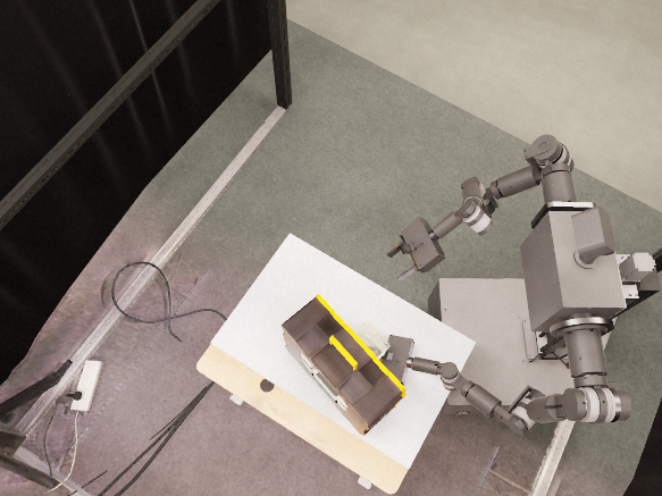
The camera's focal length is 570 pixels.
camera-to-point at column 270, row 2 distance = 2.50 m
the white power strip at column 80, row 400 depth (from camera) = 2.52 m
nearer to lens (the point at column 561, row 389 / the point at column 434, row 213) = the point at column 561, row 389
